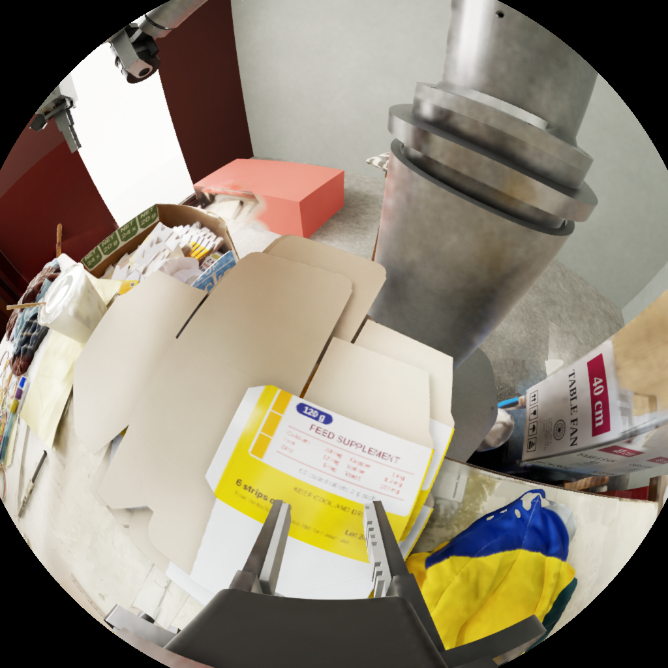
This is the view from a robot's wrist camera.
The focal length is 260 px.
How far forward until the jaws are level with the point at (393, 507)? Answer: around 19 millimetres
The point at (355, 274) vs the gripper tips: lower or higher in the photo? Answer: higher
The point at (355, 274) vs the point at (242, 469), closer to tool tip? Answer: the point at (242, 469)
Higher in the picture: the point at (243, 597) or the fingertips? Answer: the fingertips
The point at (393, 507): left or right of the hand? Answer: right
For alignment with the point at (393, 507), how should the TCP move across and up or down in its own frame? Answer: right 33 millimetres / down 13 millimetres
